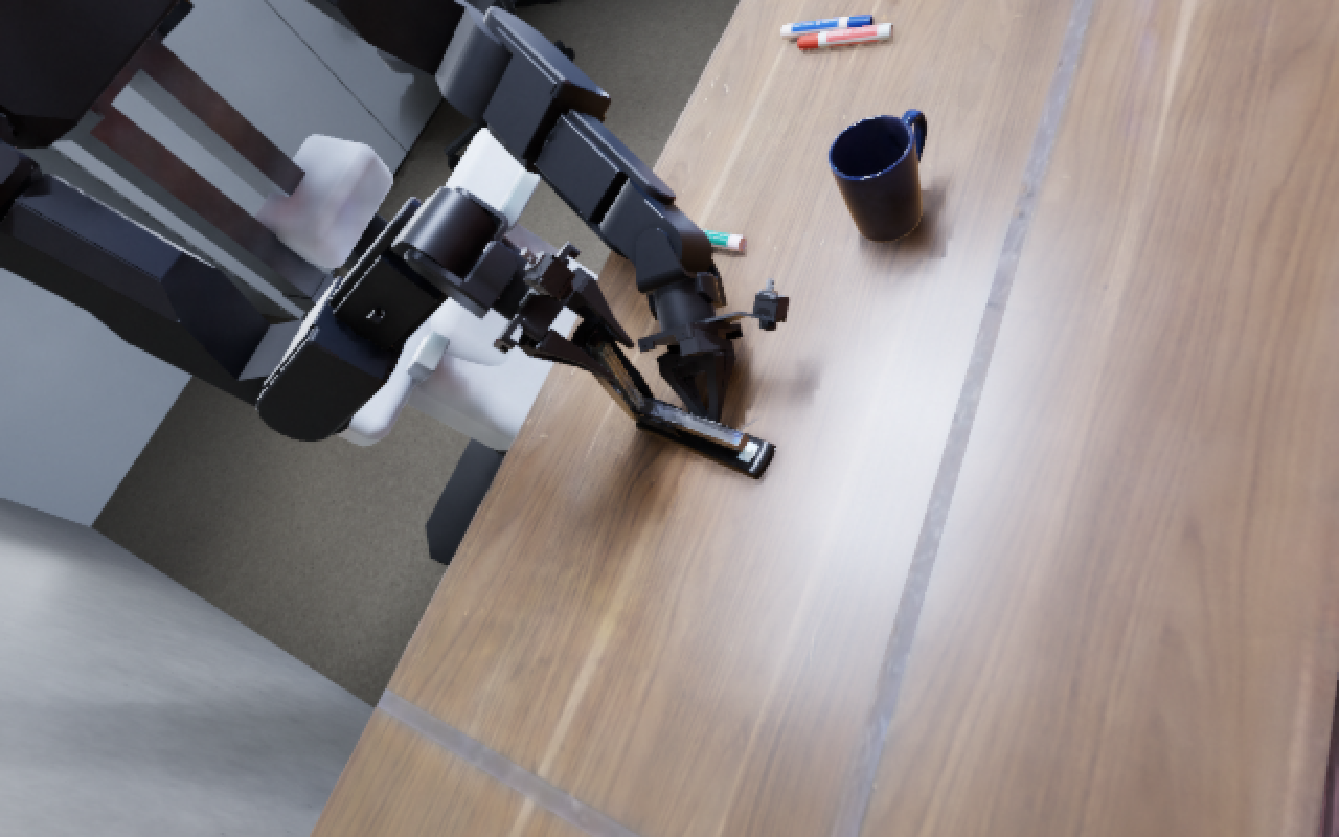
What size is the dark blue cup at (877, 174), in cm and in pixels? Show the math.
True size ≈ 12.1 cm
Opposite edges: (877, 115), (877, 242)
Size in pixels = 242 − 115 = 127 px
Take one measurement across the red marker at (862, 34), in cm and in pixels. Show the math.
True size ≈ 9.3 cm
Opposite edges: (818, 40), (893, 31)
Size in pixels = √((893 − 818)² + (40 − 31)²) = 76 px
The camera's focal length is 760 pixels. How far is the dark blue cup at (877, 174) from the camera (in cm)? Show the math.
Depth = focal length × true size / size in pixels = 760 × 12.1 / 127 = 72.4 cm
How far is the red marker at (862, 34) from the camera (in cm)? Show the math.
Depth = focal length × true size / size in pixels = 760 × 9.3 / 76 = 93.0 cm
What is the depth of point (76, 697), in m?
1.08
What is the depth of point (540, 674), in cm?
71.9
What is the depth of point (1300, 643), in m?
0.49
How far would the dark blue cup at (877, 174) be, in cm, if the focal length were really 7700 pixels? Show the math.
Depth = focal length × true size / size in pixels = 7700 × 12.1 / 127 = 733.6 cm
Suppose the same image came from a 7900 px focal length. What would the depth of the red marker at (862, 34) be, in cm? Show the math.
Depth = focal length × true size / size in pixels = 7900 × 9.3 / 76 = 966.7 cm
